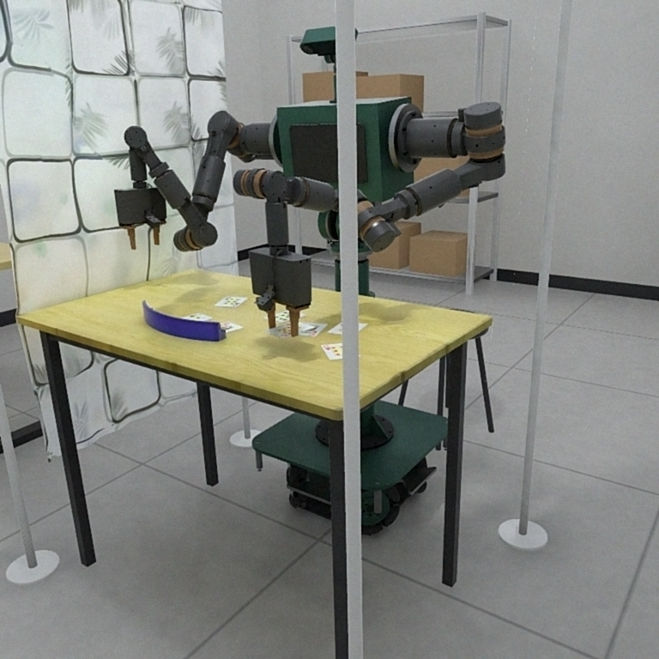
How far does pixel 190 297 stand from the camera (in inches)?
66.61

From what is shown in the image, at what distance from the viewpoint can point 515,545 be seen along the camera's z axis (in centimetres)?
181.1

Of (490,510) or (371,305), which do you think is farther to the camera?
(490,510)

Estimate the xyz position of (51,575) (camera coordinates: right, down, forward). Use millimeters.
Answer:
(-770, 679, 1756)

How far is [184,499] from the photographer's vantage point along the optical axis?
6.880 feet

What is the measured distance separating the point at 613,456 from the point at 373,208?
58.01 inches

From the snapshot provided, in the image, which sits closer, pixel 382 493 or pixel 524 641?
pixel 524 641

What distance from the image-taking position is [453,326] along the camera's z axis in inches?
55.19

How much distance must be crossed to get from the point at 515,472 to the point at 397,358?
118.7 cm

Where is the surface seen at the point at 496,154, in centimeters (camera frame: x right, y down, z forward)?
(38.8, -40.8, 147.7)

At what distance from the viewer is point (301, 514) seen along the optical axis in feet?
6.571

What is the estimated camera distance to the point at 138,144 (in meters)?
1.599

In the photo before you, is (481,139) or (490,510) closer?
(481,139)

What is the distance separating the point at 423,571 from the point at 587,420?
3.824 ft

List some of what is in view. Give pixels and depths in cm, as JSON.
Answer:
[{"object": "blue curved card holder", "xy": [191, 331], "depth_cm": 135.7}]

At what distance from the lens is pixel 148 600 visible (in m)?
1.661

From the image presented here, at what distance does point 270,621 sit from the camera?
5.180 feet

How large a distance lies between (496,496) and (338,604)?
1006 millimetres
